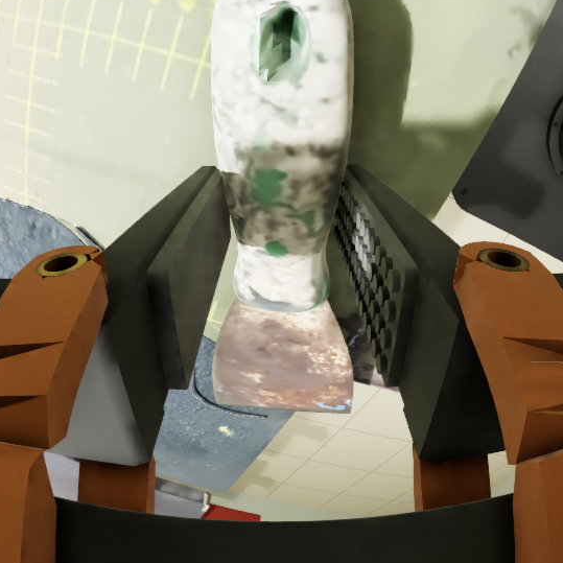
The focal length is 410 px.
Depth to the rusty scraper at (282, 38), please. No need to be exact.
3 inches, roughly.

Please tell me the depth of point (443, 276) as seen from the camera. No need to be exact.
Roughly 2 inches from the viewpoint.

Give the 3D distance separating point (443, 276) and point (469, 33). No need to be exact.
Roughly 4 inches in a straight line.

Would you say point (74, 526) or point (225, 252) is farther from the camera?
That's point (225, 252).

